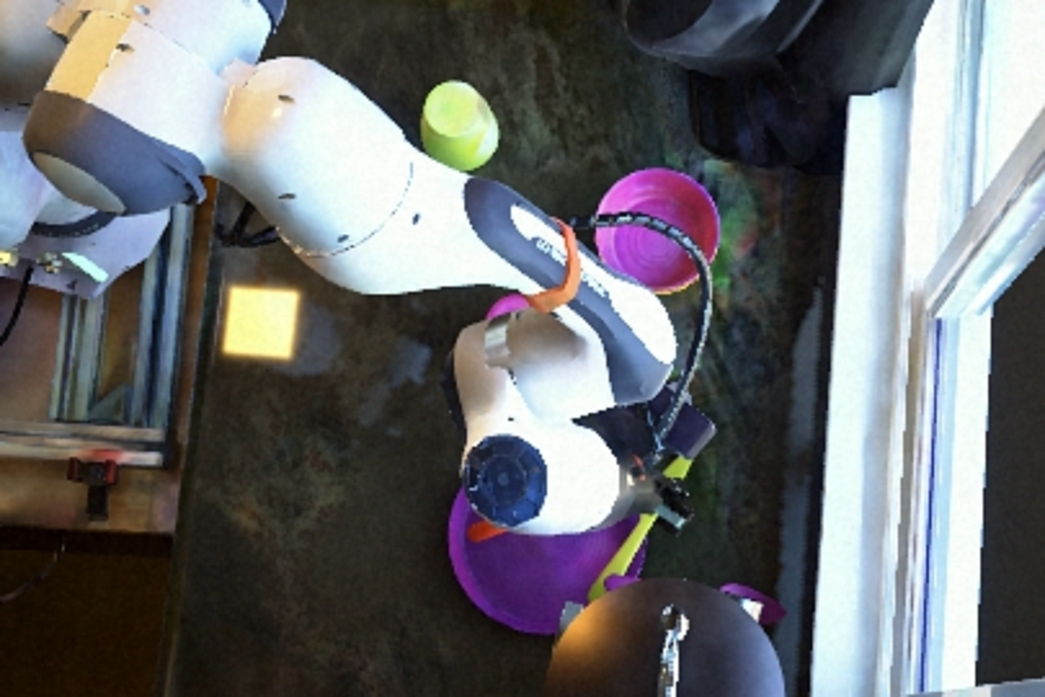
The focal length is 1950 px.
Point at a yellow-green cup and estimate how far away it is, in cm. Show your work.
Pixel: (465, 135)
Edge pixels: (421, 126), (497, 126)
Apparent size = 497 - 421 = 76 px
True size: about 7.7 cm
Distance = focal length * true size / apparent size = 1950 * 7.7 / 76 = 197.6 cm
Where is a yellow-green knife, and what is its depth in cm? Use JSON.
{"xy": [628, 553], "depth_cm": 182.5}
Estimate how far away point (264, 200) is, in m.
1.297
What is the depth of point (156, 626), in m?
2.725
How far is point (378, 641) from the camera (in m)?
1.826
